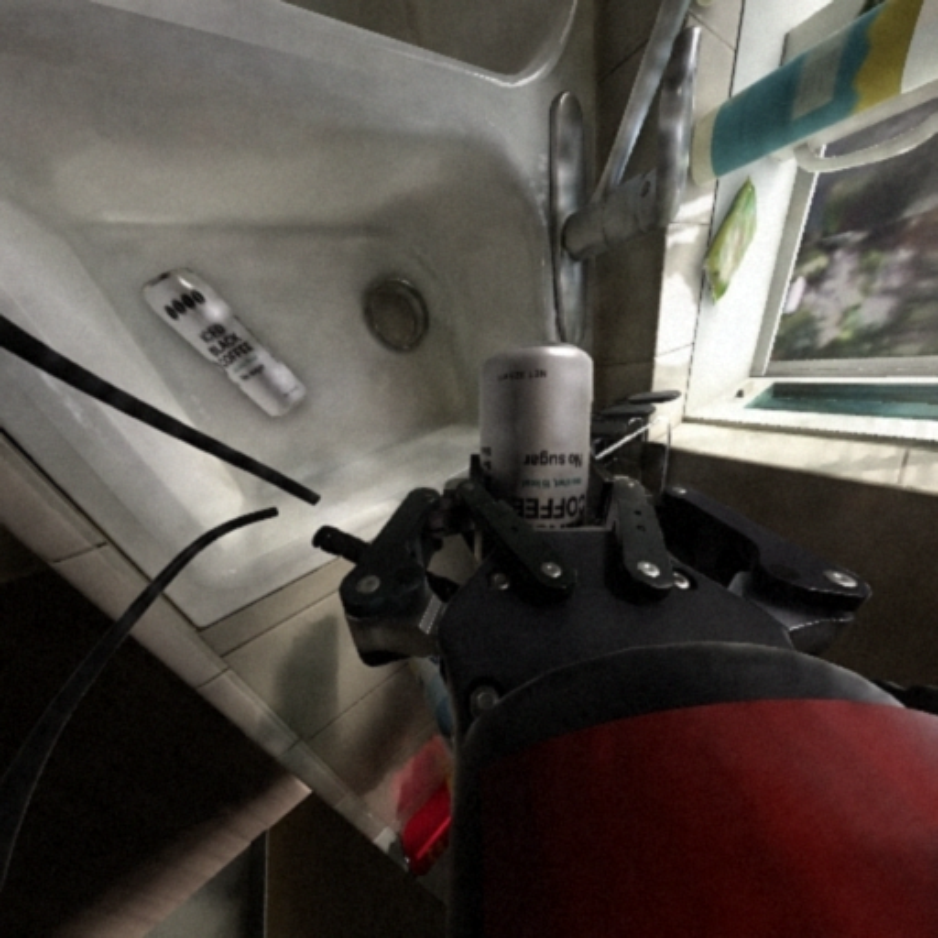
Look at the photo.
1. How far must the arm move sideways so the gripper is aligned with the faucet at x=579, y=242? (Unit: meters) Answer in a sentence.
The side-to-side move that centers the gripper on the faucet at x=579, y=242 is 0.093 meters to the right.
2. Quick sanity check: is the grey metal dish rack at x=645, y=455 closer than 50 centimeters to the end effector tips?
yes
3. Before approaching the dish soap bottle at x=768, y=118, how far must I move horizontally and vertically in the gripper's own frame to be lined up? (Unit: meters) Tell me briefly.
You'd move 0.242 meters to the right and 0.256 meters up.
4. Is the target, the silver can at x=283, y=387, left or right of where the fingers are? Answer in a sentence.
For alignment with the silver can at x=283, y=387, the direction of travel is left.
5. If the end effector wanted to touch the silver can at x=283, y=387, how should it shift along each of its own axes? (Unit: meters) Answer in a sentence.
You'd move 0.265 meters to the left, 0.017 meters up and 0.192 meters forward.
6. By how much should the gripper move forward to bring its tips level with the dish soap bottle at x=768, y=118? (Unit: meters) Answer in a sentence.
Along the gripper's pointing direction, the dish soap bottle at x=768, y=118 lies ahead of the fingertips by 0.216 meters.
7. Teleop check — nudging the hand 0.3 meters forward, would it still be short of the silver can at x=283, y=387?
no
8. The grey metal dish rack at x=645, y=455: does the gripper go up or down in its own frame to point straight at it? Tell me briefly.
Move the gripper down.
